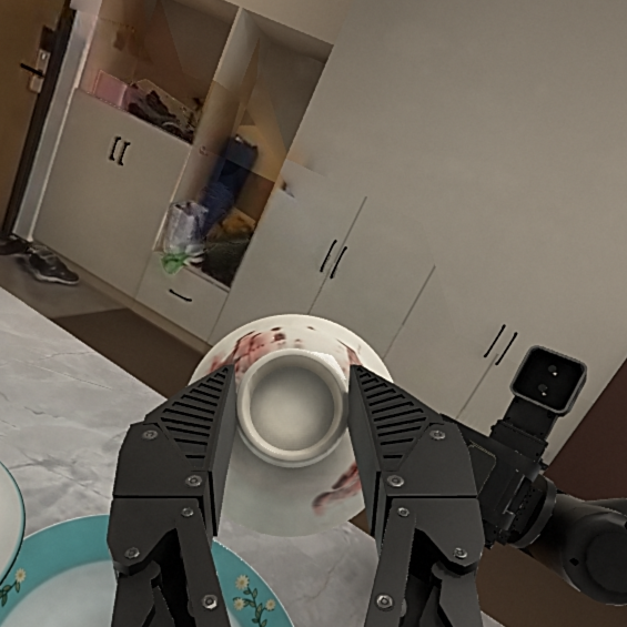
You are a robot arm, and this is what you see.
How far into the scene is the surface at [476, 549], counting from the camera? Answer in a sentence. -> The surface at [476, 549] has a depth from the camera of 11.3 centimetres.
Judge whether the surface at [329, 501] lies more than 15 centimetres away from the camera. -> Yes.
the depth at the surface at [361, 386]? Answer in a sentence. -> In camera coordinates, the surface at [361, 386] has a depth of 18.2 centimetres.
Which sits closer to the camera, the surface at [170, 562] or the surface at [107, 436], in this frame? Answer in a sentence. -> Checking the surface at [170, 562] against the surface at [107, 436], the one with less depth is the surface at [170, 562].
